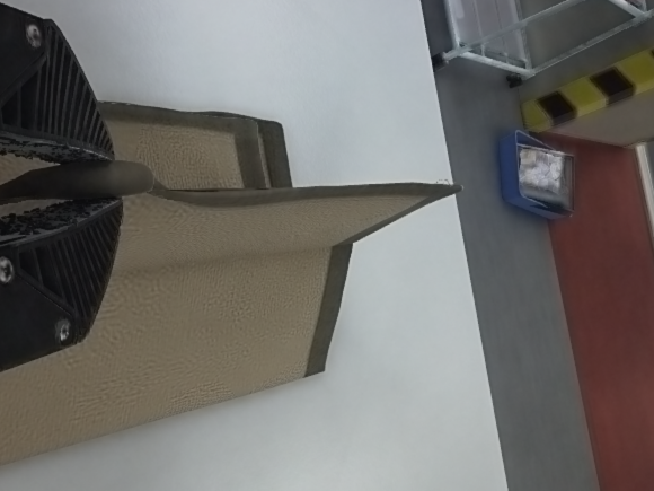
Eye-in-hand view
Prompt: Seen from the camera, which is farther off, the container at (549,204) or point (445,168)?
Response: the container at (549,204)

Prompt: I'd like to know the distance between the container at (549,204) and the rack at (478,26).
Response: 56 cm

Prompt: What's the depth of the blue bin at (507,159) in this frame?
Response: 205 cm

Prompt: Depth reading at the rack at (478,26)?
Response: 201 cm

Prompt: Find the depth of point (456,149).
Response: 195 cm

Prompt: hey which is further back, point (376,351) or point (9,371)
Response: point (376,351)

